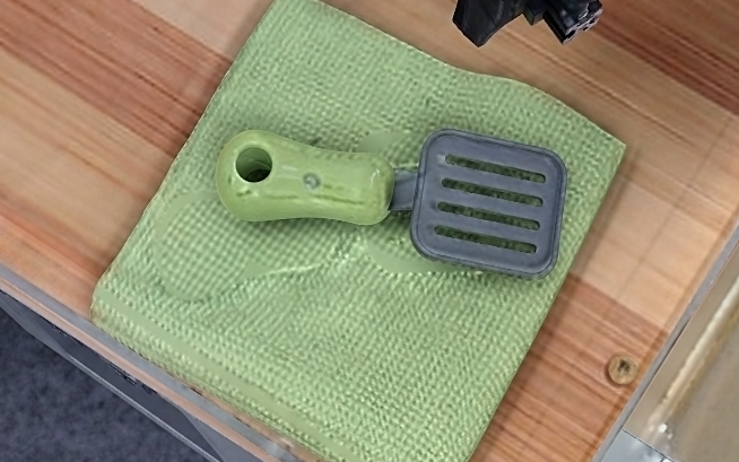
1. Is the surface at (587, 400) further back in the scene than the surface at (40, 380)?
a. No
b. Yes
a.
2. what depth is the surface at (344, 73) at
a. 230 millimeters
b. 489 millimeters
b.
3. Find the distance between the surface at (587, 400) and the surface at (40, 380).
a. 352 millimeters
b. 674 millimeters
b.
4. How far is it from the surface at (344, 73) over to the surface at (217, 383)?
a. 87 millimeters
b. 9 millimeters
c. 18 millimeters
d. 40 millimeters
a.
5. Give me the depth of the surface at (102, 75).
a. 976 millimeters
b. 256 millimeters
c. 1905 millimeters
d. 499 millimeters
d.
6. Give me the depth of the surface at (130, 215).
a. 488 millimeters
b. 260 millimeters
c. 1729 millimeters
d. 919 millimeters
a.
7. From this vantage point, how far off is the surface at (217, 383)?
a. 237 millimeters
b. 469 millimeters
b.
